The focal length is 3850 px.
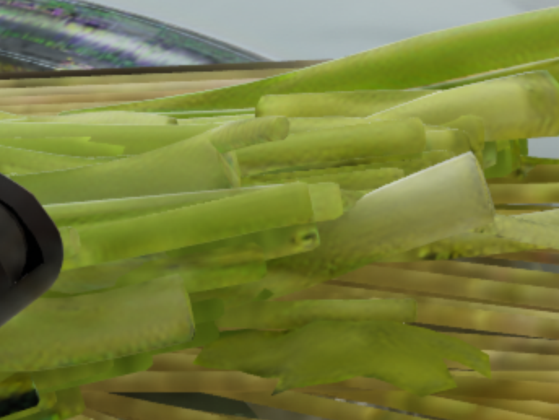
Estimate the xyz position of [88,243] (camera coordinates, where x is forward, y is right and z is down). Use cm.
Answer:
(53.3, -2.6, 0.5)

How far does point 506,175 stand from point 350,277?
39 millimetres

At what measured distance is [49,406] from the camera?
55.0 centimetres

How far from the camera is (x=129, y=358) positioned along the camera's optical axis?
0.549 metres

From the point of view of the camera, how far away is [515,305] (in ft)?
2.058

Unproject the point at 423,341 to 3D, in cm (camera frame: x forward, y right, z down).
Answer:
(53.8, 2.0, 1.8)

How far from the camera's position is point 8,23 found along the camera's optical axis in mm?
780

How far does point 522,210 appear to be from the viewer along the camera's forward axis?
2.052ft

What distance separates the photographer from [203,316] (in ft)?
1.788

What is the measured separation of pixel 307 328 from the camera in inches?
21.37

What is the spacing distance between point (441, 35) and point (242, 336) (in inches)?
4.14

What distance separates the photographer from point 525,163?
2.110 feet

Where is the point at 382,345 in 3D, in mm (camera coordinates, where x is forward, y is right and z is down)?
(534, 14, 19)

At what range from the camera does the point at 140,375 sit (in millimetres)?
613

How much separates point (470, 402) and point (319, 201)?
0.062 meters

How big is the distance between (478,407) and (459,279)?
5.3 cm

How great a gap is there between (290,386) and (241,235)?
26 mm
